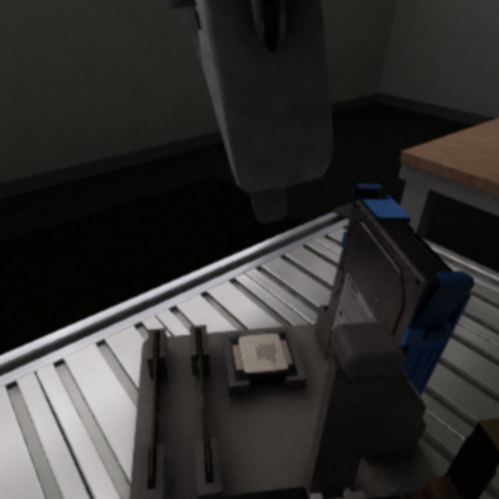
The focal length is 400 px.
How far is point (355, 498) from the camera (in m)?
0.20
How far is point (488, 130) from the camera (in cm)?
105.8
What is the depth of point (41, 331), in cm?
143.2
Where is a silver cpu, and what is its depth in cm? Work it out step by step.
Location: (260, 358)
Endpoints: (234, 360), (291, 352)
Span in the image = √((291 - 234)² + (360 - 352)²) = 58 px
Actual span ≈ 5.0 cm
Depth = focal length · actual span / span in the image = 400 · 5.0 / 58 = 34.5 cm
